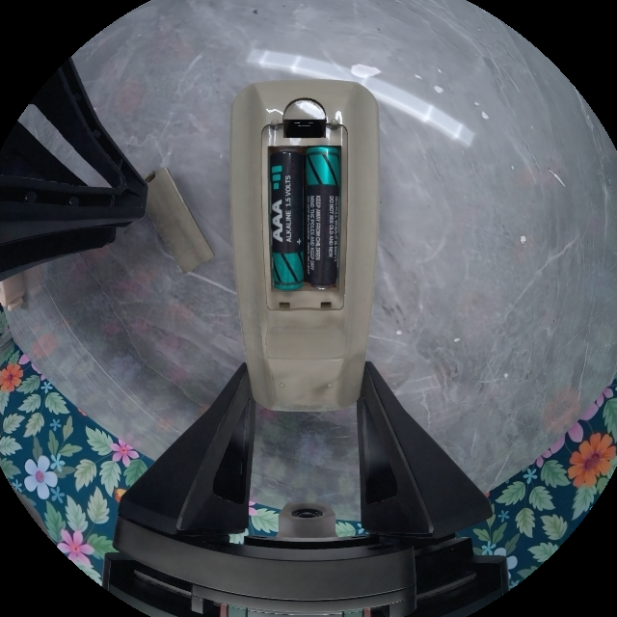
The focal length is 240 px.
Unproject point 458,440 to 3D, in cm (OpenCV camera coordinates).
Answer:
(14.4, 12.6, 17.3)

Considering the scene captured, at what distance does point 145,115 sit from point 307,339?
15.3 cm

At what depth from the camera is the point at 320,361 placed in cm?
8.5

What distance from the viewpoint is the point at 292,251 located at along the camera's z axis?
0.230ft

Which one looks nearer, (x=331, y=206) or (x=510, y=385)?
(x=331, y=206)

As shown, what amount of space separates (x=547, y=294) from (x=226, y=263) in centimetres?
20.4

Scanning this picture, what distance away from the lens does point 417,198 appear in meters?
0.094

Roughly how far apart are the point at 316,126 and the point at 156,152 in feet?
0.306

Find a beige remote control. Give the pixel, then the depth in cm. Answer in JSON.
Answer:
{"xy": [324, 323], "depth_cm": 7.7}

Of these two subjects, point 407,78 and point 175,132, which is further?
point 175,132

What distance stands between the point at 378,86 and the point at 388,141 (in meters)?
0.029

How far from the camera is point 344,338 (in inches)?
3.23

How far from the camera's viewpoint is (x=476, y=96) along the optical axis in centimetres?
6.3

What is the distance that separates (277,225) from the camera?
67 millimetres

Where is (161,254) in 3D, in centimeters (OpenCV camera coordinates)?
(-8.7, -3.2, 12.0)

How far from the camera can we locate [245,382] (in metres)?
0.089

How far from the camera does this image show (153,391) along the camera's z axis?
0.185 meters

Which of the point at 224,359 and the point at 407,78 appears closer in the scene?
the point at 407,78
